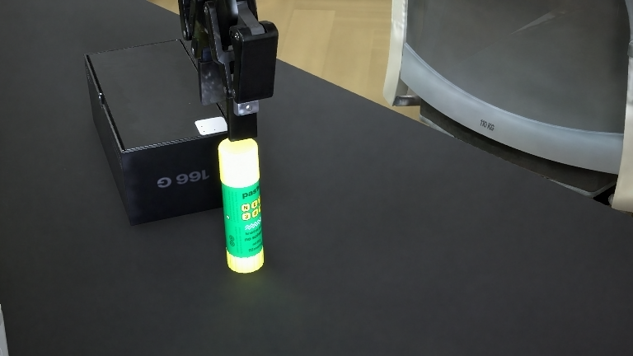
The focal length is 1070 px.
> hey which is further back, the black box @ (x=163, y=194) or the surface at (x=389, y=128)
The surface at (x=389, y=128).
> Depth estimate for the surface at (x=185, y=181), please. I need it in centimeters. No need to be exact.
Approximately 93 cm.
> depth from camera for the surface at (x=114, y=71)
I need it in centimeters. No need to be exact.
Approximately 102 cm.
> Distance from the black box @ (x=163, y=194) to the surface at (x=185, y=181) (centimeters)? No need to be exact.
Approximately 2 cm.
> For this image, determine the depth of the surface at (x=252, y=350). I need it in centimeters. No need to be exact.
Approximately 80 cm.
